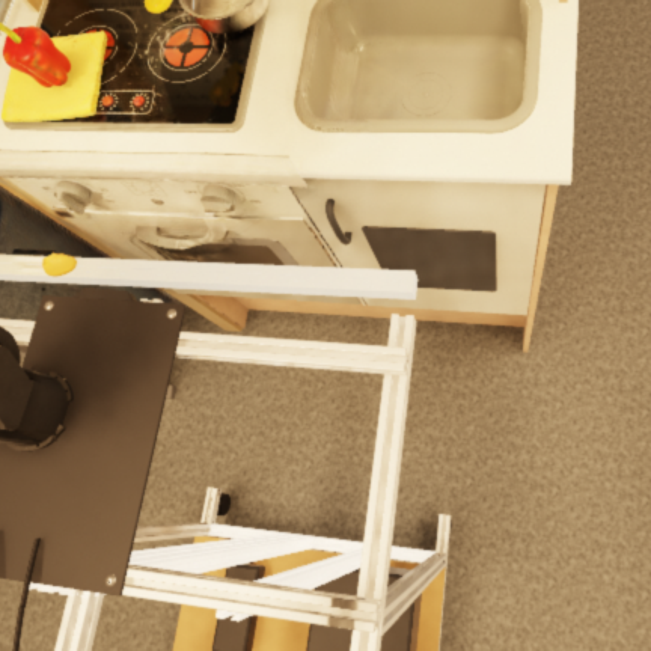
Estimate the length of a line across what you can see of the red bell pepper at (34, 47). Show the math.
Real span ≈ 4.9 cm
Edge pixels: (20, 72), (44, 31)
Span in pixels = √((44 - 20)² + (72 - 31)²) = 48 px
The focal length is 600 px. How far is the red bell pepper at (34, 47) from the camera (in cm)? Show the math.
Distance = focal length · real span / span in pixels = 600 · 4.9 / 48 = 61.2 cm
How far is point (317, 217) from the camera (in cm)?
70.6
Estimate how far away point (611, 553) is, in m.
1.08
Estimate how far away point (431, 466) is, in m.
1.16
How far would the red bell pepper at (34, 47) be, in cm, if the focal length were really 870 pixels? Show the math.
Distance = focal length · real span / span in pixels = 870 · 4.9 / 48 = 88.8 cm
